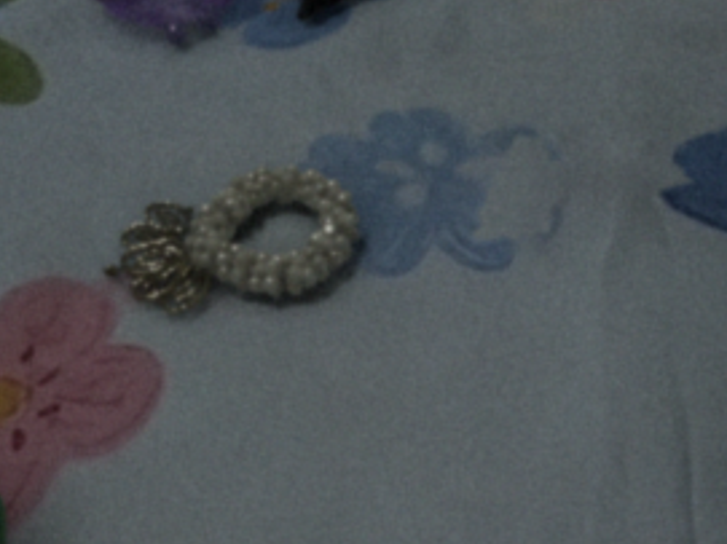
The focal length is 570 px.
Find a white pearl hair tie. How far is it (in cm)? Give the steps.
Position in the image: (213, 247)
Opposite edges: (121, 256), (358, 217)
Apparent size = √((358 − 121)² + (256 − 217)²) = 240 px
Actual size ≈ 8.4 cm
Depth = focal length × actual size ÷ apparent size = 570 × 8.4 ÷ 240 = 19.9 cm
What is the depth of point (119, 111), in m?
0.269
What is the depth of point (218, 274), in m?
0.196
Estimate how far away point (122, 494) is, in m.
0.154
